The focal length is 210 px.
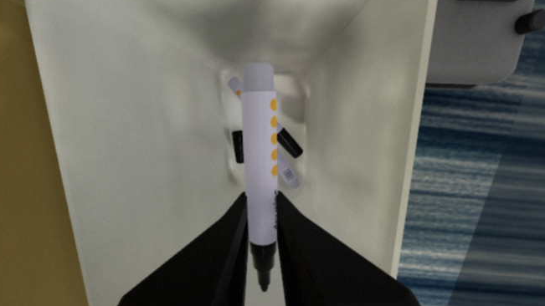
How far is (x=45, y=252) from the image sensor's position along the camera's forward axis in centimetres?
8.7

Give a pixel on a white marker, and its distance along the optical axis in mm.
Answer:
(258, 96), 89 mm

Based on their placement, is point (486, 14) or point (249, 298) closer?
point (249, 298)

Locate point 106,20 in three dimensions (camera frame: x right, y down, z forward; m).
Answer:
(-0.083, -0.066, 0.094)

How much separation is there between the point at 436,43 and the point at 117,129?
0.615 metres

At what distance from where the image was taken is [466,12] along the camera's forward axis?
18.31 inches

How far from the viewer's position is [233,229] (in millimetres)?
68

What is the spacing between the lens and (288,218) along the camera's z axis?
0.253 feet

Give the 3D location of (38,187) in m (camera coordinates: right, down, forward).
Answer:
(-0.101, 0.015, 0.080)

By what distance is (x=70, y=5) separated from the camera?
0.257 feet

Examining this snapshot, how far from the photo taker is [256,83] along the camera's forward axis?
3.48 inches

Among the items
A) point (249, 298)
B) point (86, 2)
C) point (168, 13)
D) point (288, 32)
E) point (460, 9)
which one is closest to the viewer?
point (86, 2)

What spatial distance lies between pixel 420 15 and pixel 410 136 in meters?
0.047

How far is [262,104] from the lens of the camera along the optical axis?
8.9cm

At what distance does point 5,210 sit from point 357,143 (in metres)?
0.166

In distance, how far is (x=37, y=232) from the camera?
0.082 meters

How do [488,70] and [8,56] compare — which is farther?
[488,70]

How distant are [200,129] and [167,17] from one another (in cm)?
9.8
